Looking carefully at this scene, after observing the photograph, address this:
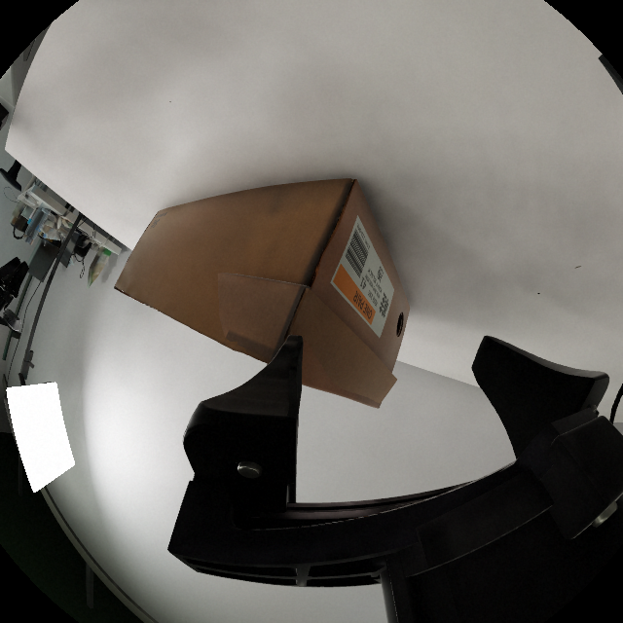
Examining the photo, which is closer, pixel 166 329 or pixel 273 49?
pixel 273 49

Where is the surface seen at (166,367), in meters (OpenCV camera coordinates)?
(-0.522, 0.202, 0.857)

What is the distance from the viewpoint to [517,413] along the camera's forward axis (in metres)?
0.09

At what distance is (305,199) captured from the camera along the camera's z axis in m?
0.17

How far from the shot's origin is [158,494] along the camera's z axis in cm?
70.3

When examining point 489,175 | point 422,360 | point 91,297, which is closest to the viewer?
point 489,175

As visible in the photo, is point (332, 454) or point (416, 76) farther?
point (332, 454)

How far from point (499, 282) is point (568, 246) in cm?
7.7

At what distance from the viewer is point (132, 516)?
0.69m

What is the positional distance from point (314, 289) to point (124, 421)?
1121 mm

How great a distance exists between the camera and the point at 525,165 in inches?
3.42

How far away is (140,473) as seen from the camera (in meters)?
0.74

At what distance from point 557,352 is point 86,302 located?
1828mm

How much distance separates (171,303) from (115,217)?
1.486ft

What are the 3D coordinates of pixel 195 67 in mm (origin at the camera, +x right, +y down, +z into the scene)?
(-67, -140, 97)

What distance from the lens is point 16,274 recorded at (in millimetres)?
304

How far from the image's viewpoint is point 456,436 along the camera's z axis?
0.58 m

